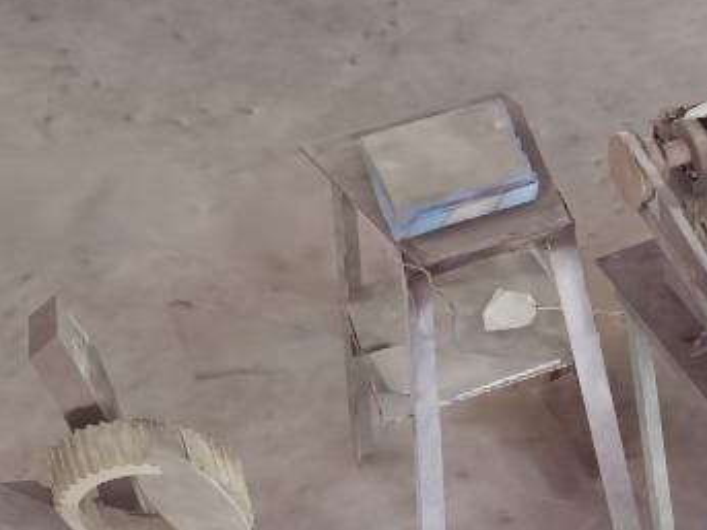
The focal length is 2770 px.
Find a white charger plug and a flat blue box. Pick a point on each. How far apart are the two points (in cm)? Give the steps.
White charger plug: at (501, 302), depth ≈ 452.8 cm
Flat blue box: at (417, 184), depth ≈ 427.2 cm
Offset across the image ≈ 20.7 cm
Depth offset = 452.8 - 427.2 = 25.6 cm
Total distance = √(offset across the image² + depth offset²) = √(20.7² + 25.6²) = 32.9 cm
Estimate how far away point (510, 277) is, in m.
4.669
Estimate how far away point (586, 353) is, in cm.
449.3
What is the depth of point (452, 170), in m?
4.288
